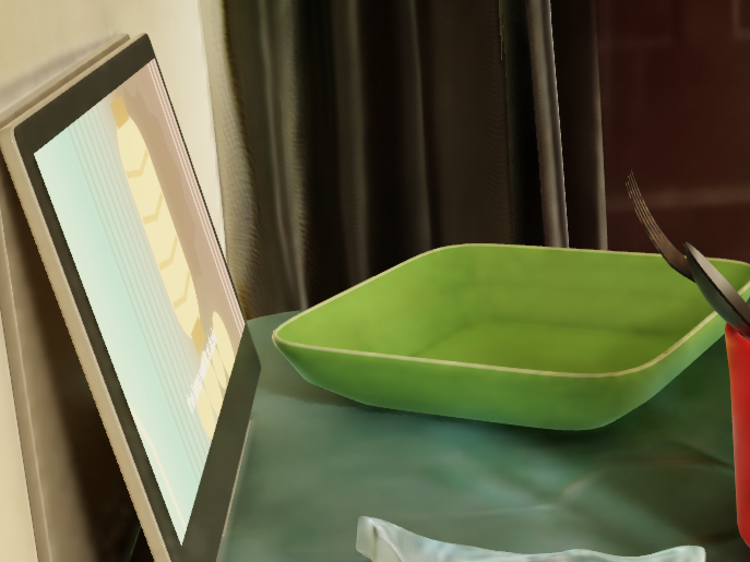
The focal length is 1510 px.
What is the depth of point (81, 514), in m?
0.536
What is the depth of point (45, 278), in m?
0.511
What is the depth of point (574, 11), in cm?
120.7
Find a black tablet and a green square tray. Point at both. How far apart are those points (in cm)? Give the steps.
Black tablet: pixel (127, 310), depth ≈ 52.3 cm
Green square tray: pixel (637, 319), depth ≈ 85.7 cm
Offset across the image ≈ 22.6 cm
Depth offset = 85.7 - 52.3 = 33.4 cm
Total distance = √(offset across the image² + depth offset²) = √(22.6² + 33.4²) = 40.3 cm
